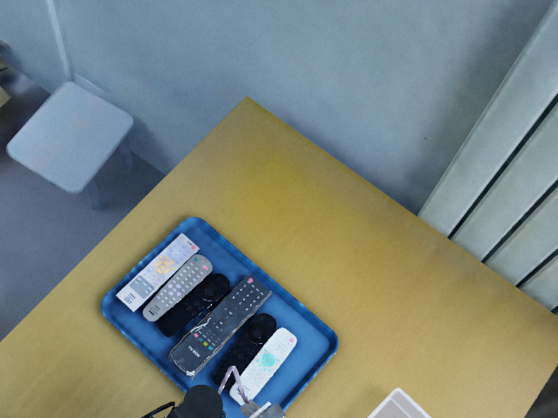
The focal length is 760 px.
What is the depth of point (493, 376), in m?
1.339
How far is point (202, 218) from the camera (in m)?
1.450
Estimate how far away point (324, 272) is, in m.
1.412
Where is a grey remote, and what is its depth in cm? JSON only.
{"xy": [190, 280], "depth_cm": 136.9}
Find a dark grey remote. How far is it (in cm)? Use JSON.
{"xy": [211, 329], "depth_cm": 132.6}
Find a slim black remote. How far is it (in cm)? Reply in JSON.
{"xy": [245, 345], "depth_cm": 132.6}
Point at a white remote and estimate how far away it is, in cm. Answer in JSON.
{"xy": [134, 295], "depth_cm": 135.2}
